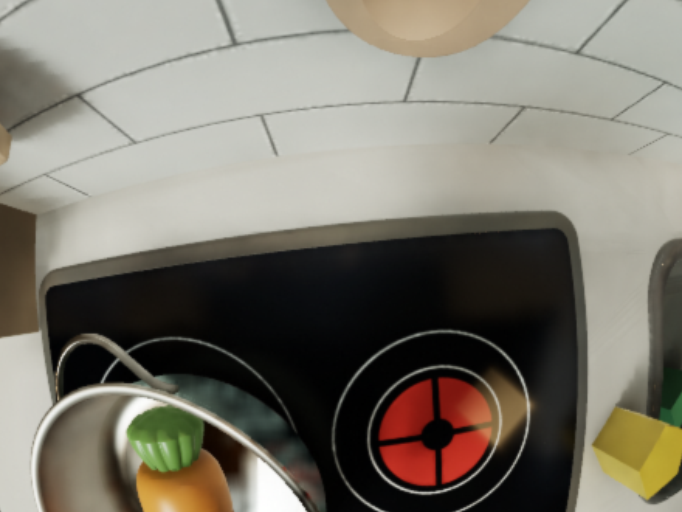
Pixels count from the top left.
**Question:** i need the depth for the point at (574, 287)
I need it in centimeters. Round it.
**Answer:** 14 centimeters

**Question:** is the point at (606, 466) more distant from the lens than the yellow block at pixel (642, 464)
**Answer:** Yes

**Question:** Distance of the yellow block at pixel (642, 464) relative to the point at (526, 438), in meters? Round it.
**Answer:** 0.06 meters

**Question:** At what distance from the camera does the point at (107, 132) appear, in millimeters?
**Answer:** 100 millimeters

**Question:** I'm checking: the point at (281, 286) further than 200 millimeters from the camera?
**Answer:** No

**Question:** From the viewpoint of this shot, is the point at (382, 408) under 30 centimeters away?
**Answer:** Yes

